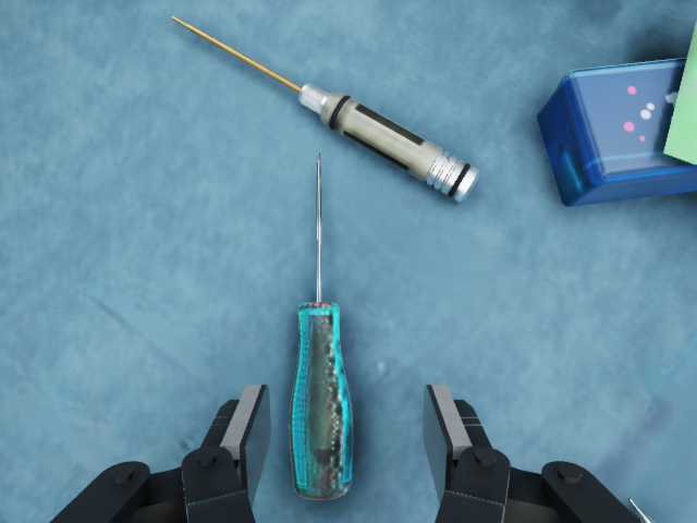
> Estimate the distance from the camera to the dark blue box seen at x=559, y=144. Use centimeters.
I'd say 23.8 cm.
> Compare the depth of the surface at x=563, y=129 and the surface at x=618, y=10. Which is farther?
Probably the surface at x=618, y=10.
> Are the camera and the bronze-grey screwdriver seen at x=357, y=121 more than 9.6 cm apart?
Yep.
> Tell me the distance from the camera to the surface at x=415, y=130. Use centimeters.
Maybe 25.5 cm.
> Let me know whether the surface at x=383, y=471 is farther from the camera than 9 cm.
Yep.
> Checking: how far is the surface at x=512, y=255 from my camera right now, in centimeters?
Looks like 24.2 cm.
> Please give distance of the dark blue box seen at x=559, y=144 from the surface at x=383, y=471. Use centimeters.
Straight line: 16.8 cm.
